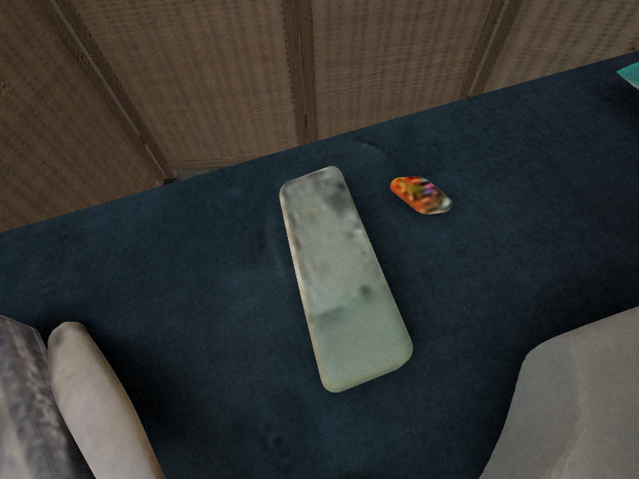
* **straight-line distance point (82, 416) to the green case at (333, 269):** 116 mm.
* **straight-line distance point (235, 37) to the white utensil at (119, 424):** 872 mm.
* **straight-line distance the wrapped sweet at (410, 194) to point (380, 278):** 66 mm.
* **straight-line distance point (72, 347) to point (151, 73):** 922 mm.
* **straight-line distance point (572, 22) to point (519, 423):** 987 mm.
